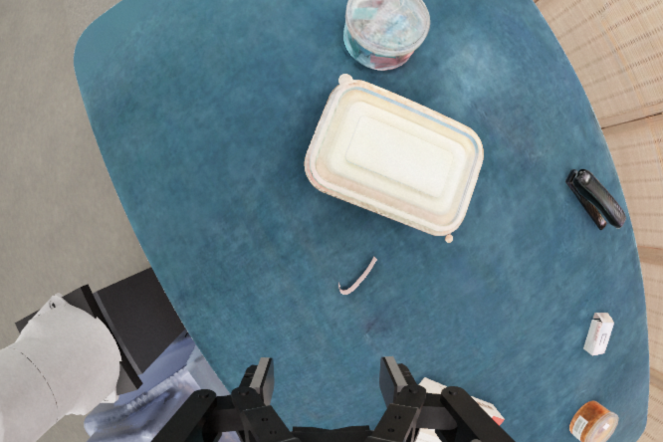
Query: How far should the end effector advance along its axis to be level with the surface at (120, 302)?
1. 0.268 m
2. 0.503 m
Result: 1.
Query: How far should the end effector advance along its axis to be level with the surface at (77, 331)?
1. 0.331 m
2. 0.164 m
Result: 2.
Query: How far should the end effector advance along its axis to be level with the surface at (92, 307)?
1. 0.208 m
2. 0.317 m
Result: 1.
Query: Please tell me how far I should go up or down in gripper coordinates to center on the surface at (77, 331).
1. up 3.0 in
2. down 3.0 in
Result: 2.
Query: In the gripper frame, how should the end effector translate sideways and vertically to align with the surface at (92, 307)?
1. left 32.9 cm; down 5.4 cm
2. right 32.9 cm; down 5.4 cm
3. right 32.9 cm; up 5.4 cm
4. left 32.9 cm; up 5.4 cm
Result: 1.
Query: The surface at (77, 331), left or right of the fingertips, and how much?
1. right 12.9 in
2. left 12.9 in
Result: 2.
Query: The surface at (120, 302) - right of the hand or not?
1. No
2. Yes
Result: 1.
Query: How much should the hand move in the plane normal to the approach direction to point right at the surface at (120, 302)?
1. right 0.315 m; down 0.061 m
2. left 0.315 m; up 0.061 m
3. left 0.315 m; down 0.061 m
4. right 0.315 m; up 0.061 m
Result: 3.
